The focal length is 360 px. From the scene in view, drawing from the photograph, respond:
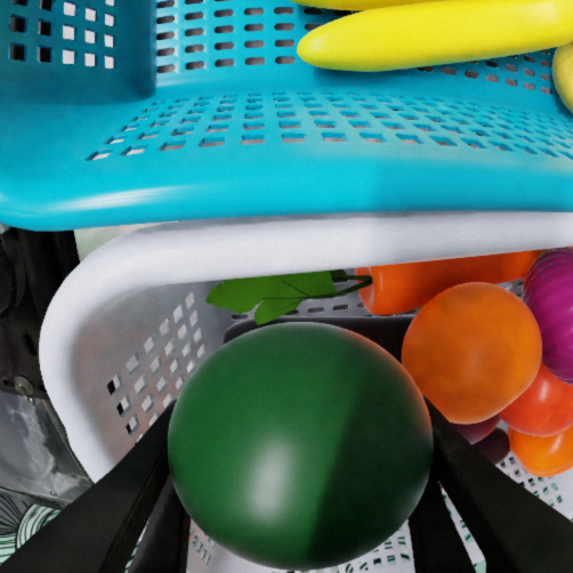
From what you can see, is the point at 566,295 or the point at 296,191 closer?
the point at 296,191

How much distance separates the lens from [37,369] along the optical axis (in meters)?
0.186

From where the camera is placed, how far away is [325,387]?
0.211ft

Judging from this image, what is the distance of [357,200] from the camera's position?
0.073 metres

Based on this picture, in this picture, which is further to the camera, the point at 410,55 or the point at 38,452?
the point at 38,452

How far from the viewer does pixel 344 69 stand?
0.134 meters

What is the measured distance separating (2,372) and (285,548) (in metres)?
0.233

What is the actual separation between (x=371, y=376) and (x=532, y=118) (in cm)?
16.0

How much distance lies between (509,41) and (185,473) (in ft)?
0.648

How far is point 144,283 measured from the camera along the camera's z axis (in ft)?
0.259

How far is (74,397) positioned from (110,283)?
47mm

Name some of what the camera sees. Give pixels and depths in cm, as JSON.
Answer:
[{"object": "orange fruit", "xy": [482, 369], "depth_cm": 12.3}, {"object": "dark green round fruit", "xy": [312, 445], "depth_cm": 5.8}, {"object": "teal basket", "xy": [30, 147], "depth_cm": 7.9}, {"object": "yellow bananas", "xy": [450, 22], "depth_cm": 11.5}]

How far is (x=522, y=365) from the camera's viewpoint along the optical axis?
4.77 inches

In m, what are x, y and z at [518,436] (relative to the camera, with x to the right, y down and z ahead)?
(0.176, 0.118, 0.220)

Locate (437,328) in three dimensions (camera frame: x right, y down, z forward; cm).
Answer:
(6.2, 1.8, 13.9)

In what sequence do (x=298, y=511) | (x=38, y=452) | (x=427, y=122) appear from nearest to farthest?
(x=298, y=511) → (x=427, y=122) → (x=38, y=452)

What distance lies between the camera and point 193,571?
162 mm

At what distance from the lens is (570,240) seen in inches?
3.21
